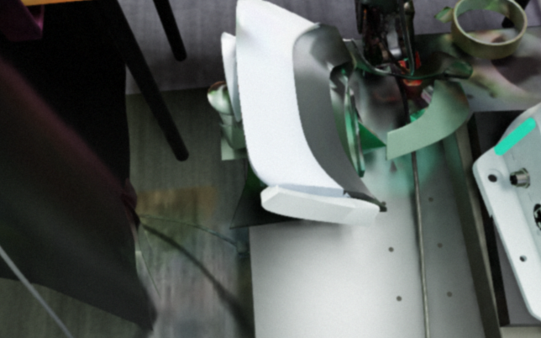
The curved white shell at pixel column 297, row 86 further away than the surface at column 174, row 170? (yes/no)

No

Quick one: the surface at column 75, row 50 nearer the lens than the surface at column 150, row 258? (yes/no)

Yes

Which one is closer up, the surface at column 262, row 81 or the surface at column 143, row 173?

Going with the surface at column 262, row 81.

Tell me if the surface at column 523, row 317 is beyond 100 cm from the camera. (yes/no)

No

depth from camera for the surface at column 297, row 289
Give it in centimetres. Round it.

Close to 54 cm.

